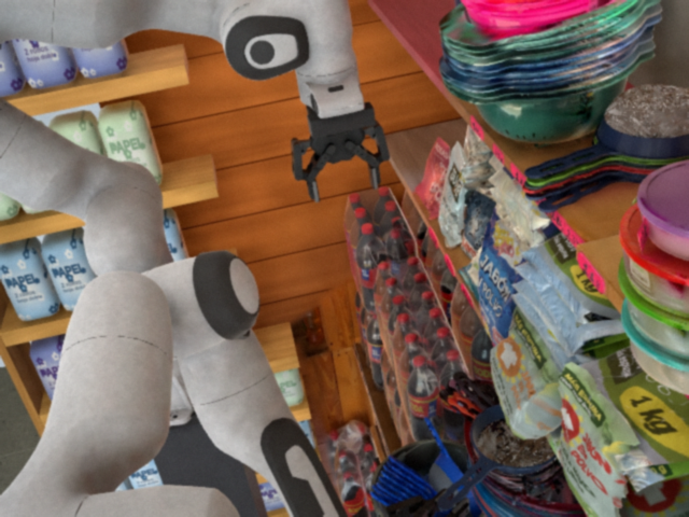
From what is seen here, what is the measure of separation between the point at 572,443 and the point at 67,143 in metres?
0.78

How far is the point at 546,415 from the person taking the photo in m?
1.12

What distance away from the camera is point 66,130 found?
1.81 meters

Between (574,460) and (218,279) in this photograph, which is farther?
(574,460)

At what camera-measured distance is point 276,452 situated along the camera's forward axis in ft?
3.15

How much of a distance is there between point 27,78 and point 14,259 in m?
0.46

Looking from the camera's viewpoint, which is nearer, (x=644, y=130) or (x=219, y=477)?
(x=644, y=130)

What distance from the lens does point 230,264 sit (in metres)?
0.90

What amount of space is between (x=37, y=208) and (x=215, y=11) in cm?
37.4

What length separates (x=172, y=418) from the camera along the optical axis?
4.252 ft

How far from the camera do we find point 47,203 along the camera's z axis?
110.7 cm

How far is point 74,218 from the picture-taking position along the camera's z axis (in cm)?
190.8

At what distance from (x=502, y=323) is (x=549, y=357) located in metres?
0.14

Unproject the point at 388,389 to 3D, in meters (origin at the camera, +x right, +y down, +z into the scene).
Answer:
(0.112, 0.337, 2.065)

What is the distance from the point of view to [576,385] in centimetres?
100.6

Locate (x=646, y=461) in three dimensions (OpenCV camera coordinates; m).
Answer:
(0.346, 0.232, 0.918)

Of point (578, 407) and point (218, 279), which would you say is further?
point (578, 407)

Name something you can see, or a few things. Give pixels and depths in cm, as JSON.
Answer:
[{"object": "blue strainer", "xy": [487, 446], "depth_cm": 134.4}, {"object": "white detergent bag", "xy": [448, 225], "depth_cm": 164.9}]
